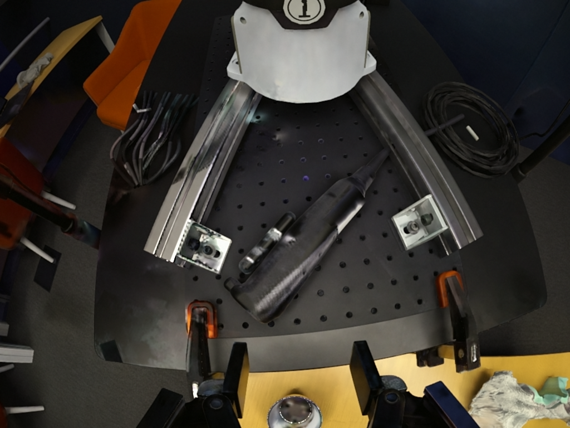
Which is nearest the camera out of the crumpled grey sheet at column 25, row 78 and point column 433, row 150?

Point column 433, row 150.

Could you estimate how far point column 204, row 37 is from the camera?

Approximately 0.461 meters.

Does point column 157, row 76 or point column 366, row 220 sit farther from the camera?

Point column 157, row 76.

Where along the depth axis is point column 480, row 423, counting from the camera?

Approximately 0.280 meters.

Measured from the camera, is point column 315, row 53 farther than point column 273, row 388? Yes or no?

No.

